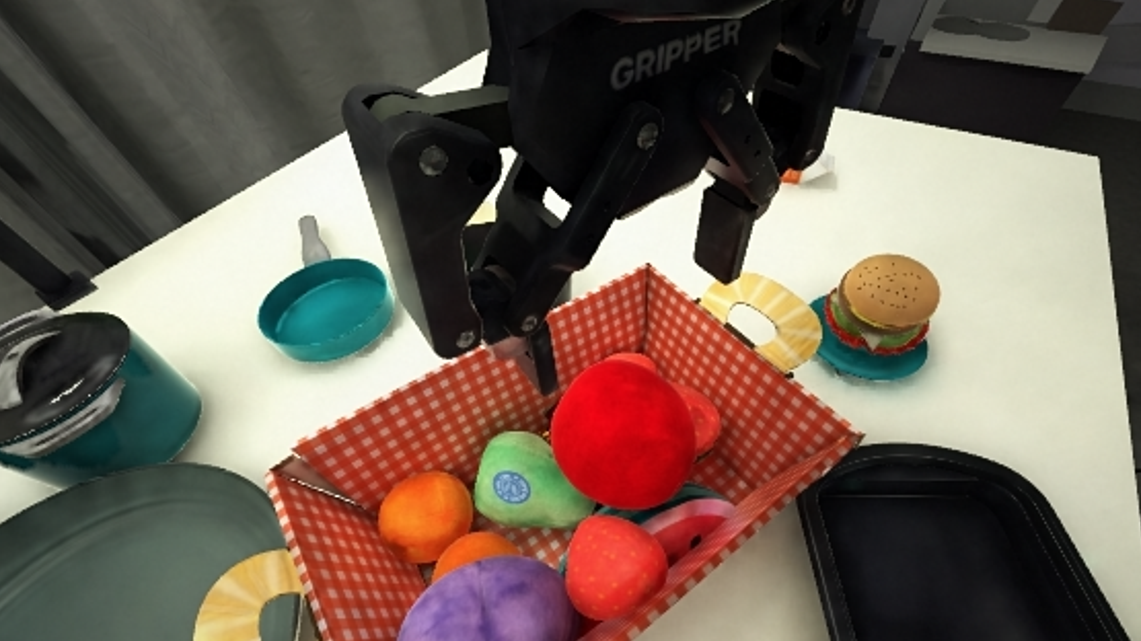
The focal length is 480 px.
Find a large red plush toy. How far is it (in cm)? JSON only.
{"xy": [648, 438], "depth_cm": 23.8}
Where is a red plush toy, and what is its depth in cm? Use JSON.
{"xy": [615, 576], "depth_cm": 22.1}
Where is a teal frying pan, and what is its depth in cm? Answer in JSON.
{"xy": [338, 300], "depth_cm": 47.1}
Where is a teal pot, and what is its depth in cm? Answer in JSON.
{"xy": [151, 395], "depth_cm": 34.6}
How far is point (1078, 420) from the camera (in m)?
0.362
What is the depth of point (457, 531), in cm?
29.2
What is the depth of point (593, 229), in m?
0.120
